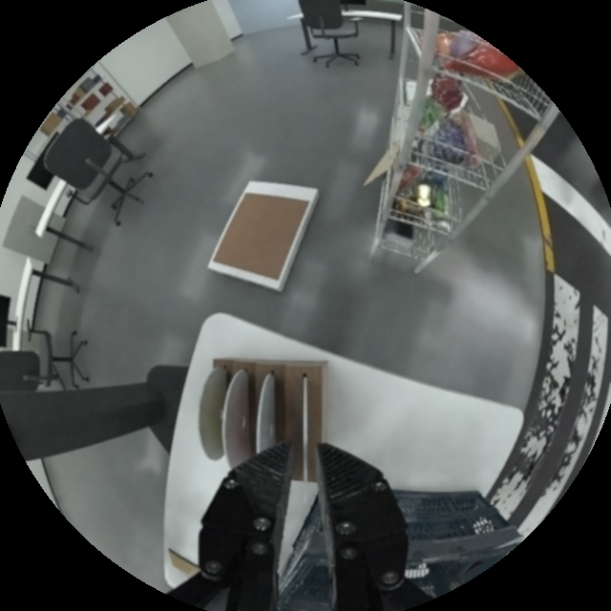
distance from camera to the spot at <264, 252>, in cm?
Approximately 110.5cm.
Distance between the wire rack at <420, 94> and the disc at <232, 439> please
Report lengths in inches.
Approximately 22.6in.
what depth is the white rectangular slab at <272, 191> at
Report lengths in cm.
Approximately 117.7cm.
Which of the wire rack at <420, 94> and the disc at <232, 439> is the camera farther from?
The wire rack.
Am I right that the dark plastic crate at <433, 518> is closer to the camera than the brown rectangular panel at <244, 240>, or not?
Yes.
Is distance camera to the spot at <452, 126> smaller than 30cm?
No.
